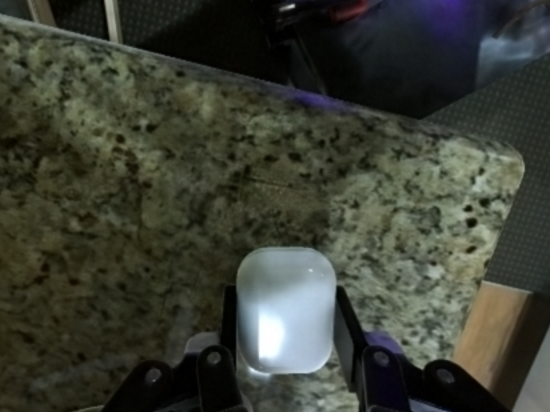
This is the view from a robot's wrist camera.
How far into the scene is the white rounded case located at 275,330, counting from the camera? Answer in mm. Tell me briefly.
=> That's 144 millimetres.
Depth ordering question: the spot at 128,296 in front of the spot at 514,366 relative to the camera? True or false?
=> true
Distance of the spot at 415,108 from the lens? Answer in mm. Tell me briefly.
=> That's 386 millimetres.
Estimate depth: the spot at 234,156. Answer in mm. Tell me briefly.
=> Looks like 160 millimetres.
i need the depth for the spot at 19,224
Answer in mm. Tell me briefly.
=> Its depth is about 162 millimetres.
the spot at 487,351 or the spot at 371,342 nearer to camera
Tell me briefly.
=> It's the spot at 371,342.
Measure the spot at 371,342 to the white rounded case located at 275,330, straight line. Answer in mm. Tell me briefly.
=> approx 39 millimetres
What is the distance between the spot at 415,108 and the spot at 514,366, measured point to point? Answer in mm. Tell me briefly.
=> I get 1564 millimetres.
